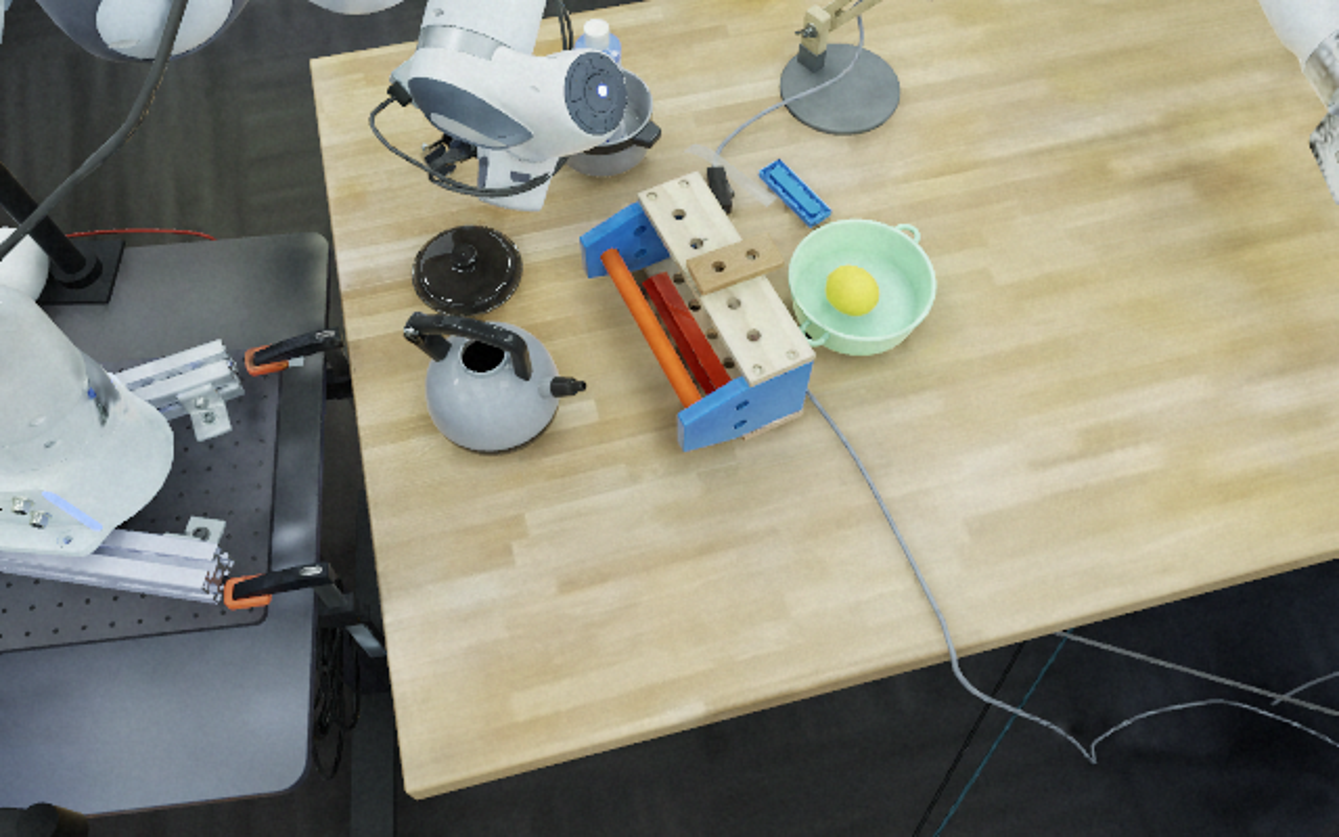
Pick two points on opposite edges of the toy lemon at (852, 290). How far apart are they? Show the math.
Actual span: about 5.6 cm
Edges: (826, 284), (878, 297)
Apparent span = sqrt((878 - 826)^2 + (297 - 284)^2) = 54 px
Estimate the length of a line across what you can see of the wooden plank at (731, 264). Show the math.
Actual span: about 9.2 cm
Edges: (692, 278), (778, 248)
Apparent span = sqrt((778 - 692)^2 + (278 - 248)^2) = 91 px
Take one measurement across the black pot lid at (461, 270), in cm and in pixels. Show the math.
Actual span: about 12.1 cm
Edges: (412, 270), (522, 270)
Apparent span = 522 - 412 = 110 px
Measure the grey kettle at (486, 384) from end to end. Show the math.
Actual span: about 17.6 cm
Edges: (410, 317), (543, 434)
Apparent span = sqrt((543 - 410)^2 + (434 - 317)^2) = 177 px
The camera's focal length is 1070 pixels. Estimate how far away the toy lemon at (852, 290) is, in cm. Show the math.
Distance = focal length * actual span / apparent span = 1070 * 5.6 / 54 = 111.0 cm
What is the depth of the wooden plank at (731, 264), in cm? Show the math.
Distance = focal length * actual span / apparent span = 1070 * 9.2 / 91 = 108.2 cm
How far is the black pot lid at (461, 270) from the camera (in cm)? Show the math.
Distance = focal length * actual span / apparent span = 1070 * 12.1 / 110 = 117.7 cm
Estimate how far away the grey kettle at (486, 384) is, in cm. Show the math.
Distance = focal length * actual span / apparent span = 1070 * 17.6 / 177 = 106.4 cm
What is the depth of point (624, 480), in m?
1.082
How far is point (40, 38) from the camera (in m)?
2.408
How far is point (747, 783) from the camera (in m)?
1.675
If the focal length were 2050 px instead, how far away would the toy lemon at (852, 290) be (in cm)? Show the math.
Distance = focal length * actual span / apparent span = 2050 * 5.6 / 54 = 212.6 cm
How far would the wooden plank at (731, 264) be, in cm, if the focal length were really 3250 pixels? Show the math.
Distance = focal length * actual span / apparent span = 3250 * 9.2 / 91 = 328.6 cm
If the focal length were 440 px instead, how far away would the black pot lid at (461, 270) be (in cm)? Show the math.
Distance = focal length * actual span / apparent span = 440 * 12.1 / 110 = 48.4 cm
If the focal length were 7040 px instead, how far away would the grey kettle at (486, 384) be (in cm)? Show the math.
Distance = focal length * actual span / apparent span = 7040 * 17.6 / 177 = 700.0 cm
